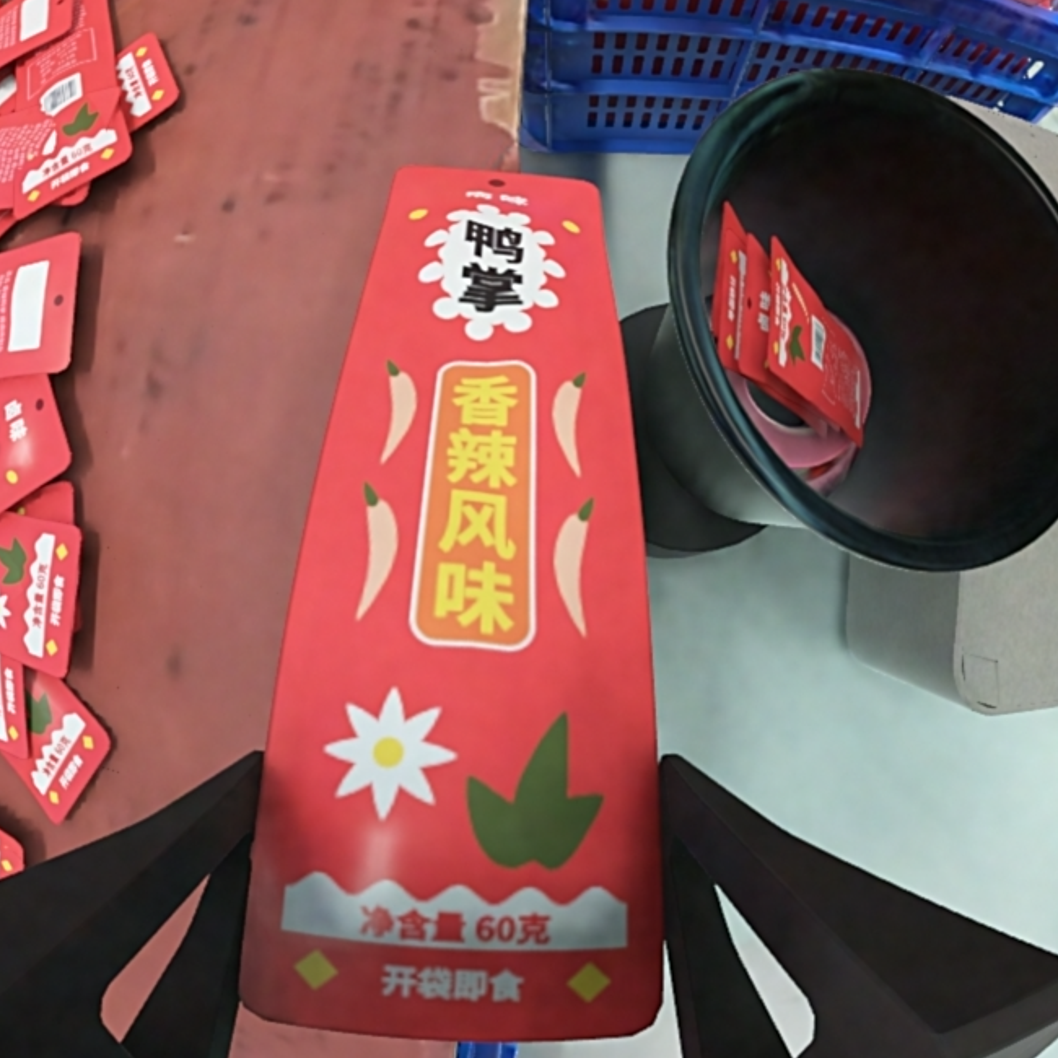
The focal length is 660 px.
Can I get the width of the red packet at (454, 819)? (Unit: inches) around 2.6 in
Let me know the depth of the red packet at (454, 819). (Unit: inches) around 3.6 in
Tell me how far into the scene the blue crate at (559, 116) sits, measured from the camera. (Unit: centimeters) around 62.5 cm
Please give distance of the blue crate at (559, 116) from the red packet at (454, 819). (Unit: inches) around 27.6 in
